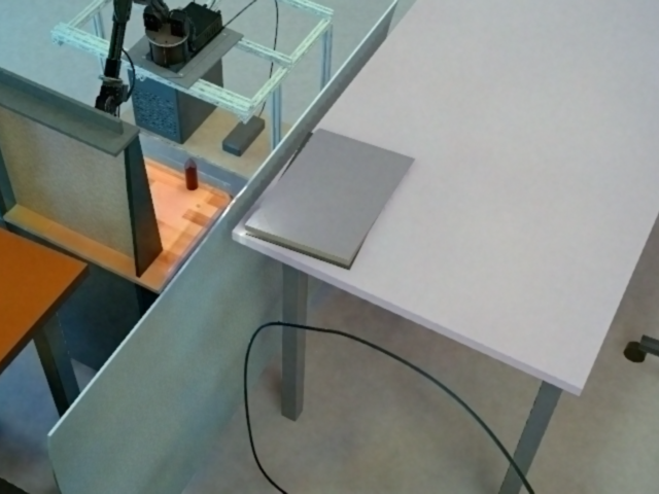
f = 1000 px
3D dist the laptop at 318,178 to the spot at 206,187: 0.33 m
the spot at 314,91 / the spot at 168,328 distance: 1.44 m
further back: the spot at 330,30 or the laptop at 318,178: The spot at 330,30
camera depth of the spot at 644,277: 2.75 m
